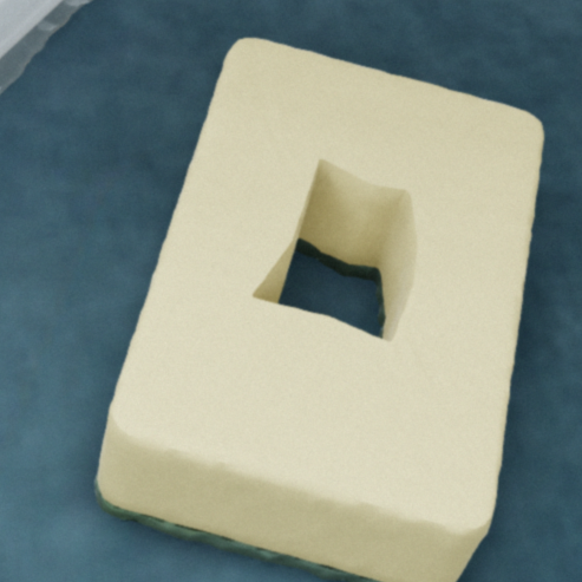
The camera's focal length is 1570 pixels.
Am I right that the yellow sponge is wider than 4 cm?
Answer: yes
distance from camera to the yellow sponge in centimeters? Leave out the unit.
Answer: 32.3
